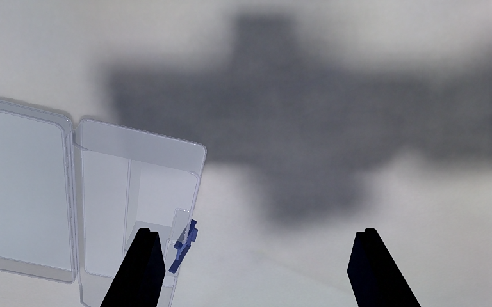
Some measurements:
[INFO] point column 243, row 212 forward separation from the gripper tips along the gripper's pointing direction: 7 centimeters
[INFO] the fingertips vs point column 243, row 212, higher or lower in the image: lower
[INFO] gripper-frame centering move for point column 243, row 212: 1 centimeter to the left, 4 centimeters down
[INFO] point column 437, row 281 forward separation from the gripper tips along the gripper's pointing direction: 7 centimeters
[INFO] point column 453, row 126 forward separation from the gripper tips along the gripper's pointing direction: 6 centimeters
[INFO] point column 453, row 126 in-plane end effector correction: 10 centimeters to the right, 2 centimeters up
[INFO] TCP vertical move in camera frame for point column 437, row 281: down
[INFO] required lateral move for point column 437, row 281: right
